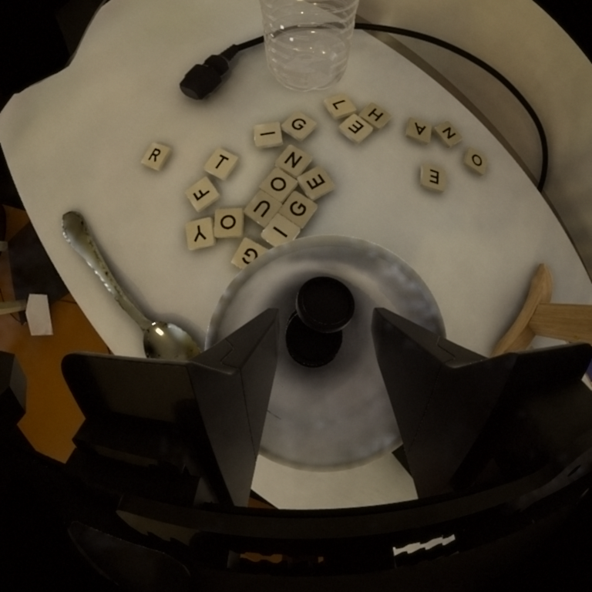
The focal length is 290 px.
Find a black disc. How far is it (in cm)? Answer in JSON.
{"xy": [332, 311], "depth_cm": 15.6}
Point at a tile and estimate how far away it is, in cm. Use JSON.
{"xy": [270, 133], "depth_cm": 18.2}
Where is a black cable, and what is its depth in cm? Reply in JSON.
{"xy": [442, 45], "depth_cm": 14.7}
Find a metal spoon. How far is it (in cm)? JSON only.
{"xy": [168, 343], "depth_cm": 18.7}
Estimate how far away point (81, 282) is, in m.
0.190
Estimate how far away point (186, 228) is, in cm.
18.3
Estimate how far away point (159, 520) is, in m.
0.026
